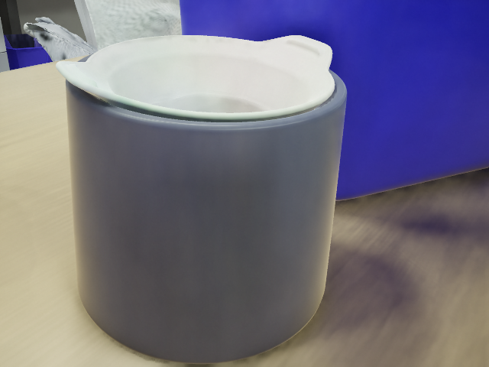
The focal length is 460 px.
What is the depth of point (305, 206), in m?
0.130
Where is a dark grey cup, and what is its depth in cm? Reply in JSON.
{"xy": [195, 288], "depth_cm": 12.8}
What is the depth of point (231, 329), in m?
0.137
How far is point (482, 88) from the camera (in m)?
0.225
